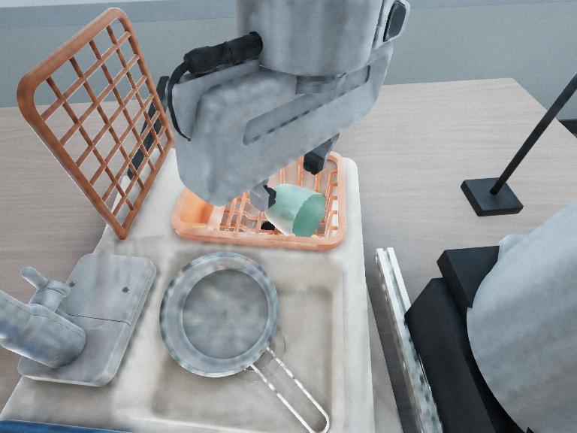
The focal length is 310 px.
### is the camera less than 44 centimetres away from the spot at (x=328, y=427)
Yes

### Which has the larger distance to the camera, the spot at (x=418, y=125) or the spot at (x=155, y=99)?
spot at (x=418, y=125)

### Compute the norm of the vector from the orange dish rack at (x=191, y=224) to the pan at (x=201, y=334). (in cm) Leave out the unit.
9.9

